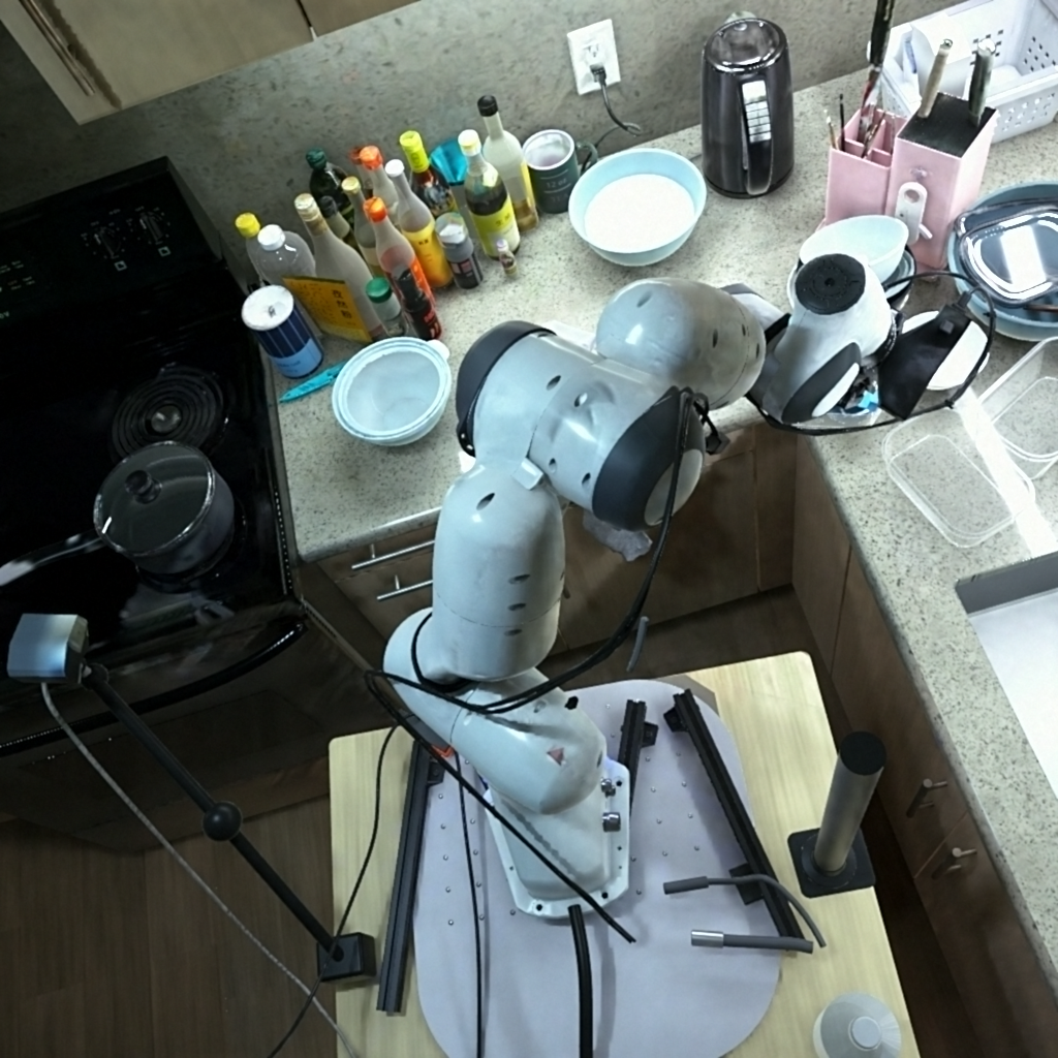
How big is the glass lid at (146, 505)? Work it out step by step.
True span ≈ 18.9 cm
Edges: (107, 545), (201, 451)
Apparent span = sqrt((201 - 107)^2 + (545 - 451)^2) = 133 px
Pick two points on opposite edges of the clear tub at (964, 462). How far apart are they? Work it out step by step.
True span ≈ 12.9 cm
Edges: (918, 508), (990, 442)
Apparent span = sqrt((990 - 918)^2 + (508 - 442)^2) = 98 px
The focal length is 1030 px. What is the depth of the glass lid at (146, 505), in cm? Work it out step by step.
Depth = focal length * true span / apparent span = 1030 * 18.9 / 133 = 146.4 cm
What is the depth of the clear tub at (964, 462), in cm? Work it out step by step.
Depth = focal length * true span / apparent span = 1030 * 12.9 / 98 = 135.6 cm
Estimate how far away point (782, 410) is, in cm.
109.3
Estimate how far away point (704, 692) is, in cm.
136.6
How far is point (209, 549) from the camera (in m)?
1.52
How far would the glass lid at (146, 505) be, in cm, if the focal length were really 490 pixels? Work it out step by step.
Depth = focal length * true span / apparent span = 490 * 18.9 / 133 = 69.6 cm
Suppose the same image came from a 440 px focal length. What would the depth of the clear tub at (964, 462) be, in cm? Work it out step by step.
Depth = focal length * true span / apparent span = 440 * 12.9 / 98 = 57.9 cm
